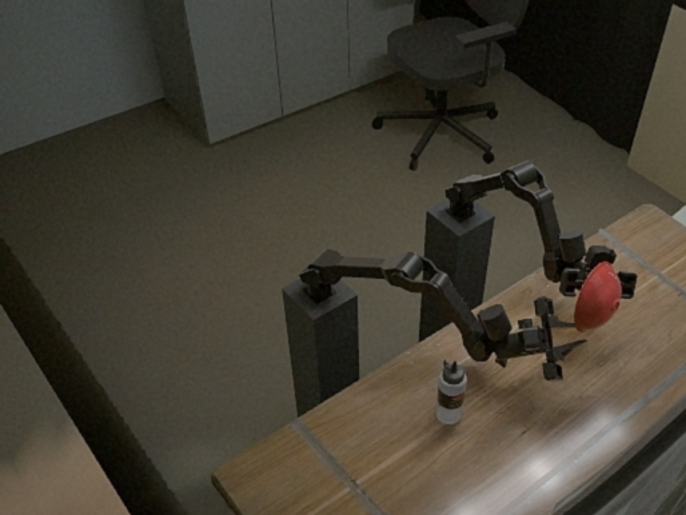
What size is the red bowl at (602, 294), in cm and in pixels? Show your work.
Actual size ~ 15.5 cm
Opposite edges: (589, 330), (611, 264)
Apparent size = sqrt((611 - 589)**2 + (330 - 264)**2) = 70 px
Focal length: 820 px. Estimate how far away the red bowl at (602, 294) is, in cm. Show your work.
Depth = focal length * actual size / apparent size = 820 * 15.5 / 70 = 181.6 cm
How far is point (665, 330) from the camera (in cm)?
209.5
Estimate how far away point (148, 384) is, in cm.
297.2
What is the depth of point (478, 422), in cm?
188.0
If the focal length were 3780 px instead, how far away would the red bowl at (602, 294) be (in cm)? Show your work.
Depth = focal length * actual size / apparent size = 3780 * 15.5 / 70 = 837.0 cm
